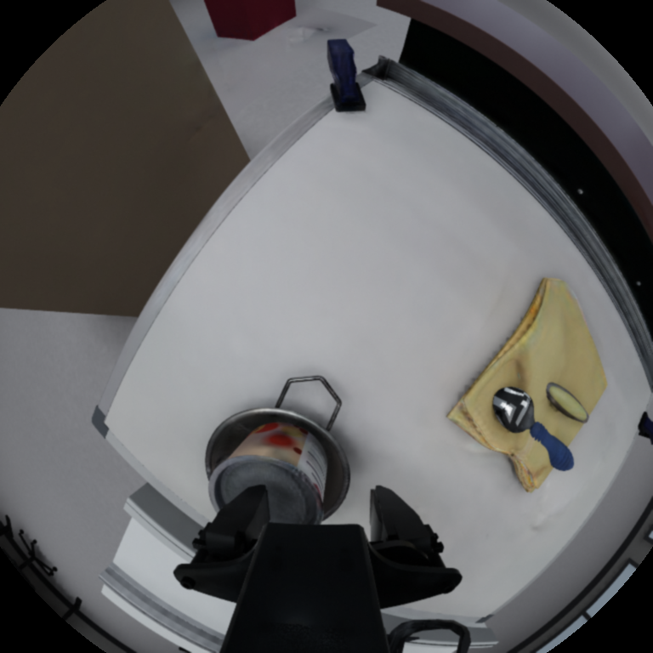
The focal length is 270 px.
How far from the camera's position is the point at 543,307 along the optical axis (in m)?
0.174

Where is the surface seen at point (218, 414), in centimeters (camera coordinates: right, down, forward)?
(-8.1, 6.7, 18.7)

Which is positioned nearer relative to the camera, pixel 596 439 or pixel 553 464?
pixel 553 464

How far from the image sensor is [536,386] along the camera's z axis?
167mm

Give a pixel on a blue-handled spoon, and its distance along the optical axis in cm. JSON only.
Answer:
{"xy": [519, 418], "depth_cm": 16.2}

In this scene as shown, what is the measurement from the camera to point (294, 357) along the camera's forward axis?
0.187m

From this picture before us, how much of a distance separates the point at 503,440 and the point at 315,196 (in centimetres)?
24.0

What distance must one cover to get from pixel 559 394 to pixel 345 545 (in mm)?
224

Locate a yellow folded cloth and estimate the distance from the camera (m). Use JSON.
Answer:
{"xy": [545, 343], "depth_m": 0.169}

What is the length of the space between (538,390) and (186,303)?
0.939 feet

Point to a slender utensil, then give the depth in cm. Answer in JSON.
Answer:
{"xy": [567, 398], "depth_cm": 16.6}

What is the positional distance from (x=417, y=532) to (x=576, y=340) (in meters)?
0.232

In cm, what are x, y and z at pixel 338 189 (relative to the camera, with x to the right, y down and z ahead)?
(0.9, -10.4, 18.8)

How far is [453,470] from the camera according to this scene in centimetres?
18.6

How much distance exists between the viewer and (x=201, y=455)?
7.35 inches

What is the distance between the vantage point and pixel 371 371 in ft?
0.614

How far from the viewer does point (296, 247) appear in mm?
188

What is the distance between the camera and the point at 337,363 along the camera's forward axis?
0.187m
